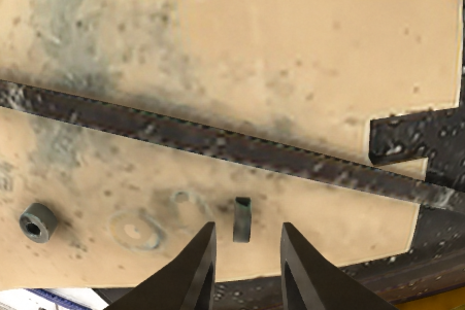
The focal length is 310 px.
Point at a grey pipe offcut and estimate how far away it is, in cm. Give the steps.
Position in the image: (241, 236)
Edge pixels: (242, 196), (242, 242)
Span in the image = 242 − 196 = 46 px
Real span ≈ 1.8 cm
Distance = focal length × real span / span in the image = 310 × 1.8 / 46 = 12.1 cm
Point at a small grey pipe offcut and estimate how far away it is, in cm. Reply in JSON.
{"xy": [41, 227], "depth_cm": 12.6}
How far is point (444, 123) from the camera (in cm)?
11.5
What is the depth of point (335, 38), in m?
0.098
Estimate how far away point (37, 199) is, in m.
0.132
